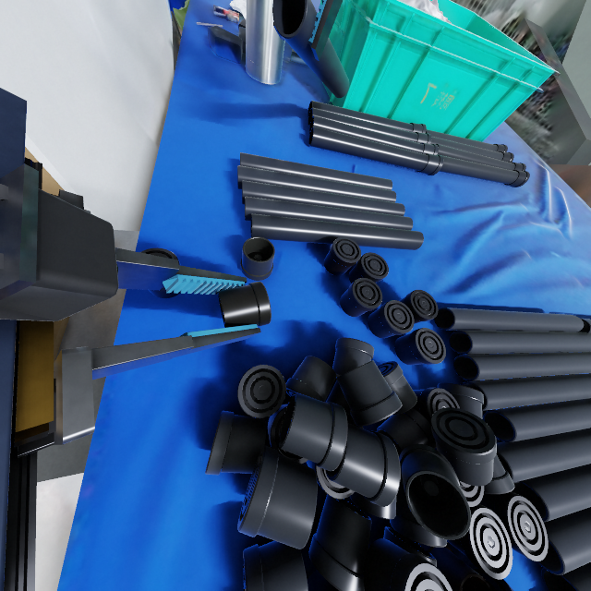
(1) Give an estimate of the distance between the black cap located at (467, 439) and the tube located at (301, 234). I need it in cm.
Solution: 20.8 cm
(2) Give me the depth of the black cap located at (467, 439). I need it in cm.
Solution: 12.3 cm
(3) At what distance from the camera does pixel (444, 166) appear? I need it in cm.
Solution: 38.4 cm
(4) distance camera pixel (396, 418)
I need it in cm.
Solution: 15.6 cm
(5) Which is nearer to us in this shot, pixel (311, 218) or pixel (208, 278)?
Solution: pixel (208, 278)
(6) How much farther into the scene does pixel (450, 87) lie than pixel (449, 579)? I need it in cm.
Solution: 25.4 cm
(7) In this picture, how far from the camera is the tube located at (301, 234)? I need it in cm.
Solution: 21.5 cm
